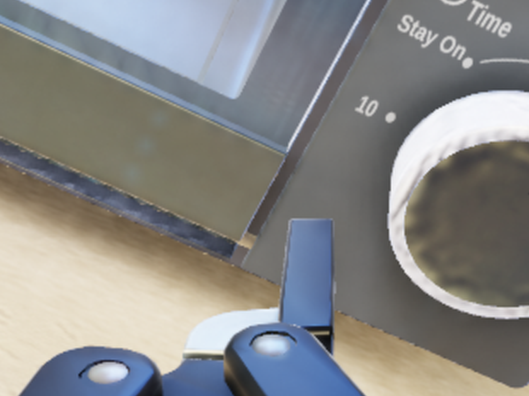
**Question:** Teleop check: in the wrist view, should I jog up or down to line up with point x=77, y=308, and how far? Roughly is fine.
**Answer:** Just 3 cm down.

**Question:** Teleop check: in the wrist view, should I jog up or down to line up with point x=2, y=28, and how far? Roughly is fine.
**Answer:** Just 3 cm up.

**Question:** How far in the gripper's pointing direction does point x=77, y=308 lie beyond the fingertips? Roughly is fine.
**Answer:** Looks like 4 cm.

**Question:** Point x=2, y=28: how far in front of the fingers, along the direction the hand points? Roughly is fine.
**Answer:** 3 cm in the pointing direction.

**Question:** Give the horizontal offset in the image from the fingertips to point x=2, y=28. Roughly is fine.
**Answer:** Something like 9 cm to the left.

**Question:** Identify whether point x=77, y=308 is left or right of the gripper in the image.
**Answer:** I'm going with left.

